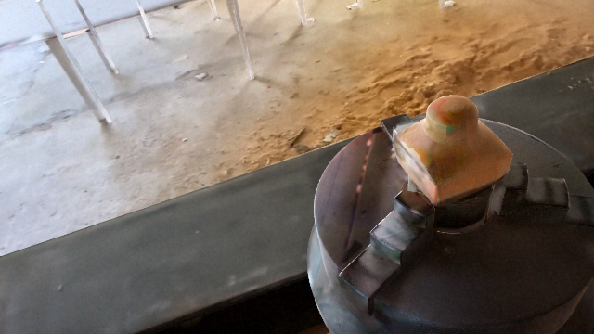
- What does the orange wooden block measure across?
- 52 millimeters
